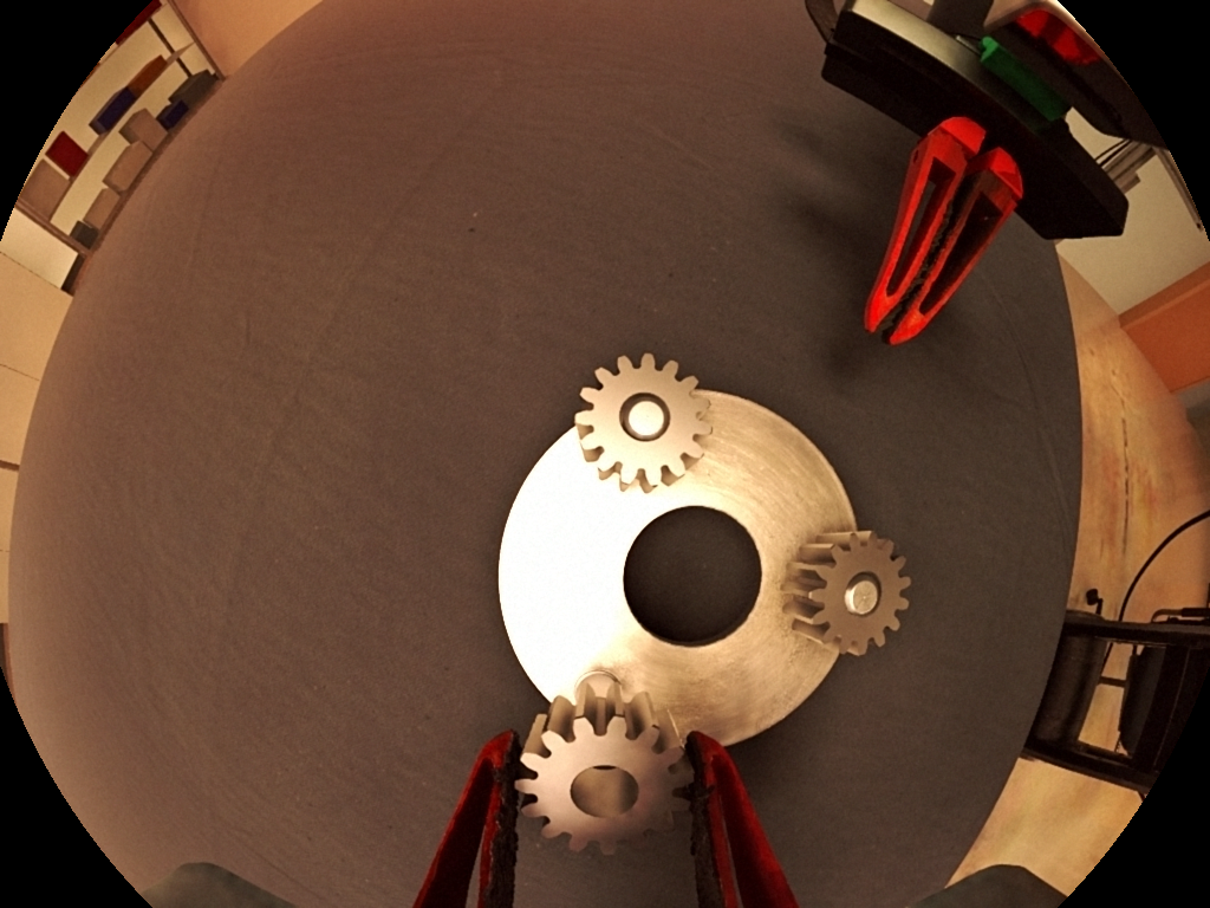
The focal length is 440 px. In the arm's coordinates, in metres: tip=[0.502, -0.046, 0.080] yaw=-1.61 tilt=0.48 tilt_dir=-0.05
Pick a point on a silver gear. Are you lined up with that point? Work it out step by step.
Silver gear: pixel (854, 633)
Spot straight below the gripper: (604, 726)
Error right in the picture ≈ 0.082 m
Error up in the picture ≈ 0.023 m
Picture right, in the arm's axes = (cos(yaw), sin(yaw)) = (cos(-1.61), sin(-1.61)) = (-0.039, -0.999)
Picture up, in the arm's axes = (-sin(yaw), cos(yaw)) = (0.999, -0.039)
Move = error right × picture right + error up × picture up = 0.082 × (-0.039, -0.999) + 0.023 × (0.999, -0.039) = (0.020, -0.083) m
New position = tip + move = (0.502, -0.046) + (0.020, -0.083) = (0.522, -0.129) m
Distance to move = √(0.020² + (-0.083)²) = 0.085 m
Lined up (within 0.02 m)? 0.085 ≥ 0.02, so no
